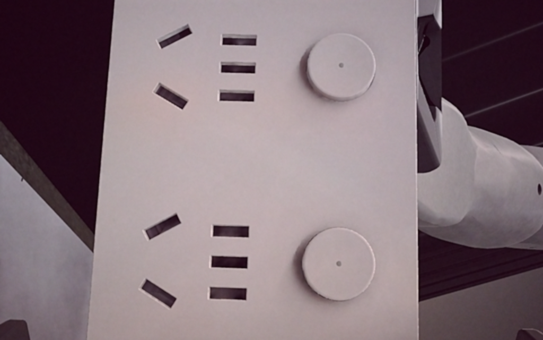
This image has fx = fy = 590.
**Assess if the point at (201, 194) is at a larger distance from the camera than the point at (102, 111).**
nope

**How far off is the point at (95, 130) from the point at (261, 76)? A rough figure will do.**
148 cm

**Say the depth of the point at (95, 130). A rough figure will do.**
154 cm

**Depth estimate for the point at (153, 199), please. A rough figure will do.**
13 cm

**Need to know the nearer one: the point at (53, 55) or the point at (413, 338).**
the point at (413, 338)

**How much distance separates the camera from the point at (261, 76)? A rough figure will do.**
13 cm

